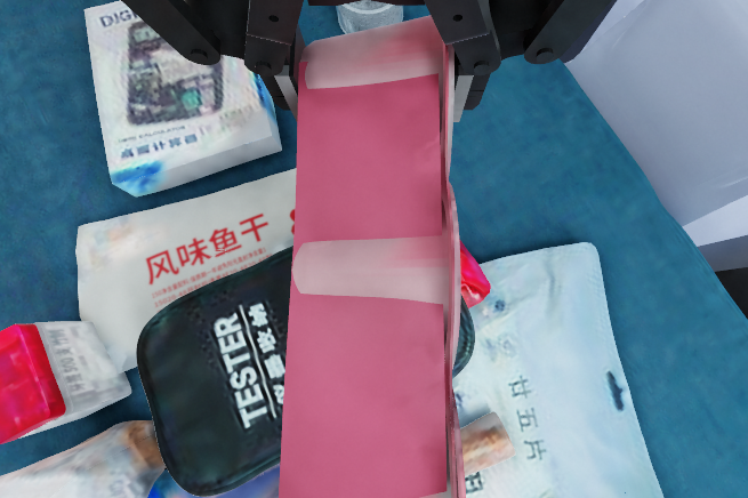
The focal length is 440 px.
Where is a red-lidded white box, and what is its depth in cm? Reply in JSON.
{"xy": [14, 392], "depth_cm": 26.6}
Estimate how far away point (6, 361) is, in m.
0.269
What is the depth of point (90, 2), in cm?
39.1
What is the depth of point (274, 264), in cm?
29.1
